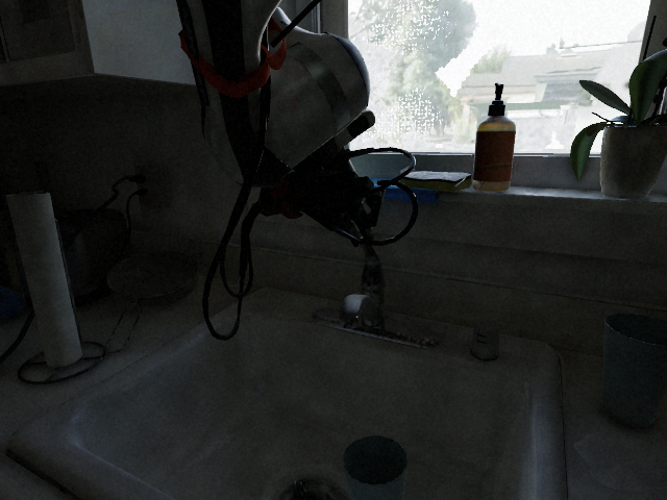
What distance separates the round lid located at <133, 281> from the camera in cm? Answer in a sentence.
The round lid located at <133, 281> sits about 95.1 cm away.
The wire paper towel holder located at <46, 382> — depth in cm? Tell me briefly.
Maybe 61.5 cm.
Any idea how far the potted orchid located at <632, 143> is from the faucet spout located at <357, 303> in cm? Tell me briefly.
Close to 47.1 cm.
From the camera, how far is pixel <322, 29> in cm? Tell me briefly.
94.7 cm.
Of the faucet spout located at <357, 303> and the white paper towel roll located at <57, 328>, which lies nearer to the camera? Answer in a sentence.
It looks like the faucet spout is nearer.
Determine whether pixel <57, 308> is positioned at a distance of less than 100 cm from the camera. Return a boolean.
True
